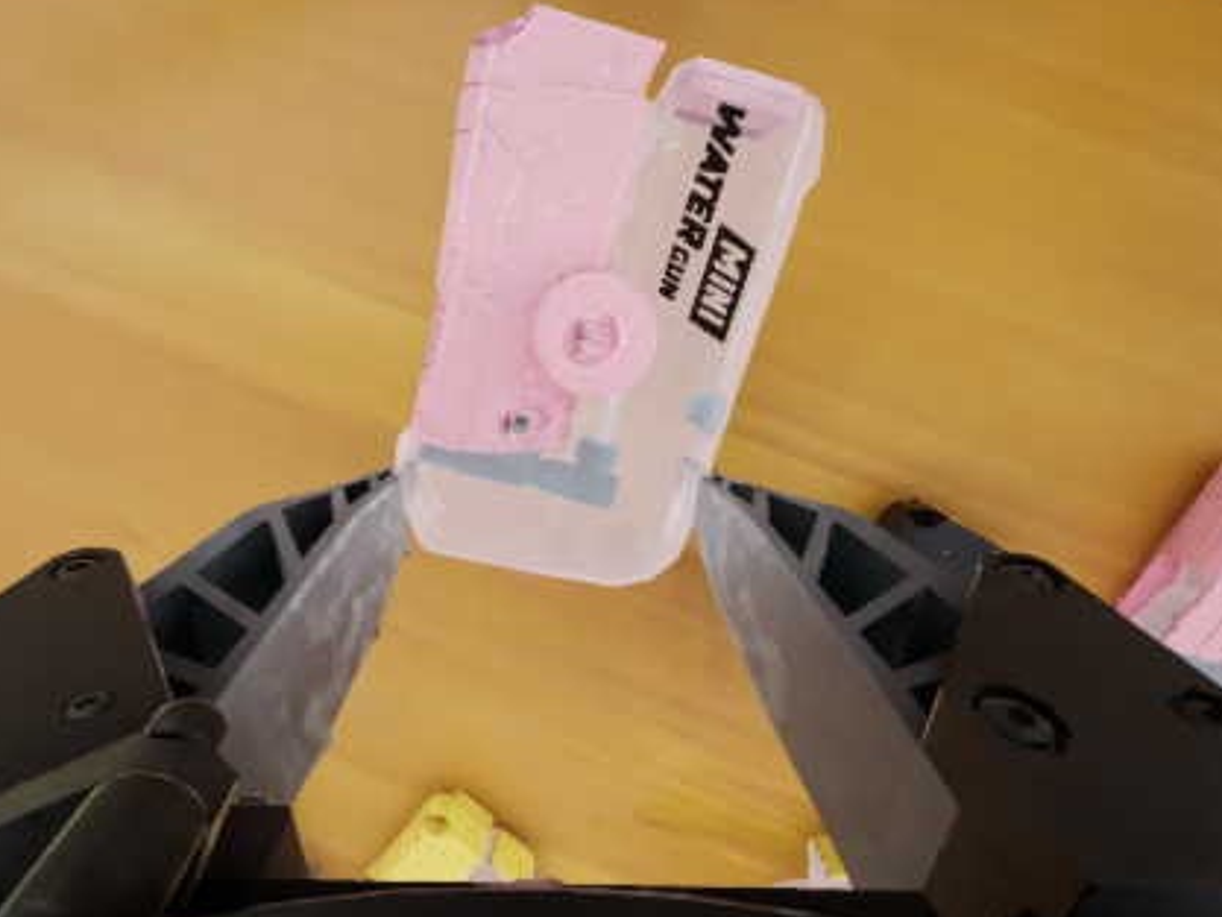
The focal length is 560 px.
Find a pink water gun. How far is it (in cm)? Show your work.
Pixel: (649, 268)
Opposite edges: (551, 576), (658, 41)
Apparent size = sqrt((658 - 551)^2 + (576 - 41)^2) = 546 px
Physical size: about 9.1 cm
Distance = focal length * physical size / apparent size = 560 * 9.1 / 546 = 9.3 cm
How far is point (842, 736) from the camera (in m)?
0.059
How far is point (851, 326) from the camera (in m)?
0.206
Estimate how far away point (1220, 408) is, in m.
0.197
